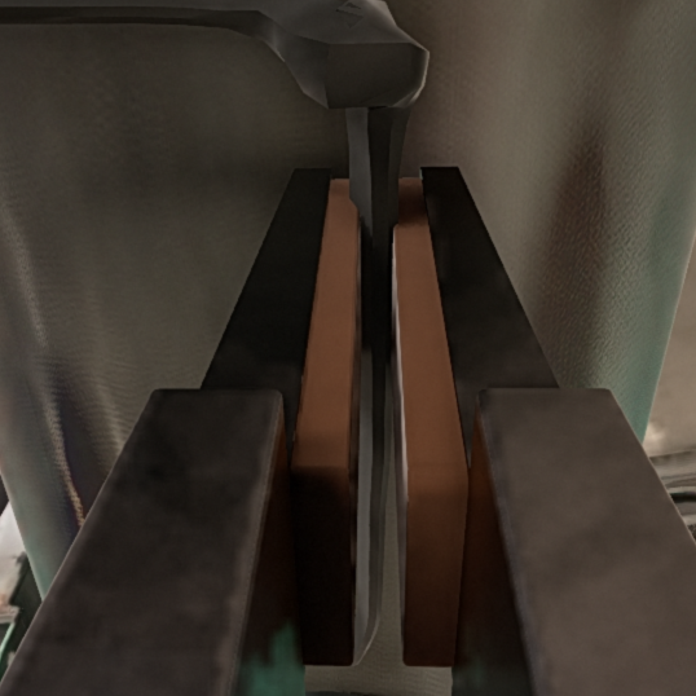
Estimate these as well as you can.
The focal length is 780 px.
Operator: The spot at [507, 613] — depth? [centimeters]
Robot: That's 2.7 centimeters.
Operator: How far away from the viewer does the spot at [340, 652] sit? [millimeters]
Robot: That's 45 millimeters.
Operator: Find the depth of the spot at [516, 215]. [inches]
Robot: 3.8 inches or so.
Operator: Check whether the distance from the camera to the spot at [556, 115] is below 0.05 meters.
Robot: no
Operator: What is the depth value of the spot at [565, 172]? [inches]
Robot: About 3.9 inches from the camera.
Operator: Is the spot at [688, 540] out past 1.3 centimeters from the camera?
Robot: yes
